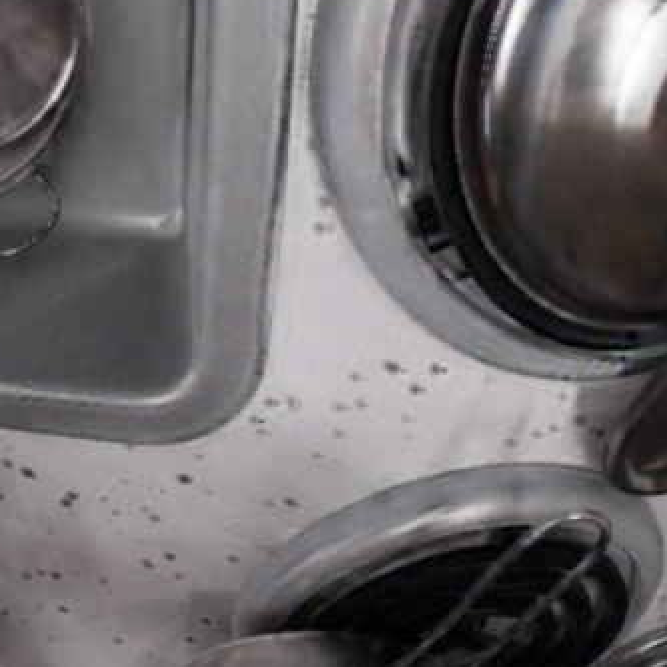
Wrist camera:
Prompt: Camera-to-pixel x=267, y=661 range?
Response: Around 17.9 centimetres

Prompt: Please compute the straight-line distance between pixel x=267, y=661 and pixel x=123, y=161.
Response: Around 14.0 centimetres

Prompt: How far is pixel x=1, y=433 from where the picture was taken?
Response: Around 16.6 centimetres

